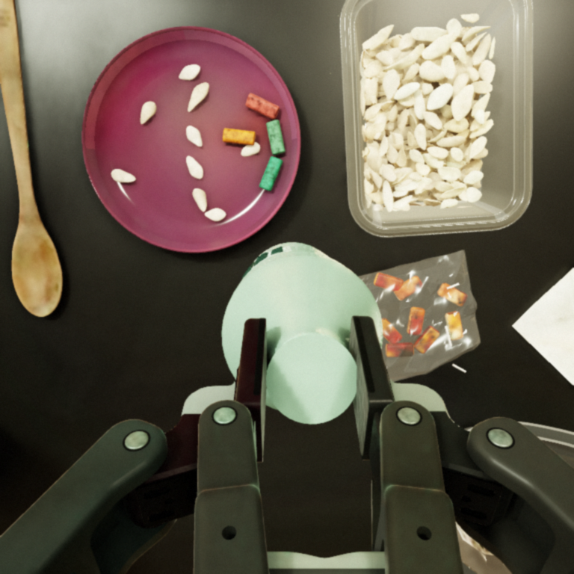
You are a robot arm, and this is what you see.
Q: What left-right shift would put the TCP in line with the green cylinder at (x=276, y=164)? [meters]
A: For the fingers to line up with the green cylinder at (x=276, y=164), the hand should shift 0.016 meters to the left.
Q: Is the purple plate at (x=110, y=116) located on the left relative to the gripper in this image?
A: yep
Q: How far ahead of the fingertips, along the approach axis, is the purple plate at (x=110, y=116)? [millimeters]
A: The axial distance from the jaws to the purple plate at (x=110, y=116) is 327 millimeters.
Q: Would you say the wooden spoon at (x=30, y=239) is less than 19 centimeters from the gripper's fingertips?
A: nope
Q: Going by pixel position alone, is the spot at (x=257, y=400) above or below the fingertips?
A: The spot at (x=257, y=400) appears below the fingertips in the picture.
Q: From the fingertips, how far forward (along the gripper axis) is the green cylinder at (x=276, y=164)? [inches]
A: Looking down the gripper's axis, the fingertips are behind the green cylinder at (x=276, y=164) by 11.9 inches.
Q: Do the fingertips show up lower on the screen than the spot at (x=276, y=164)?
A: Yep.
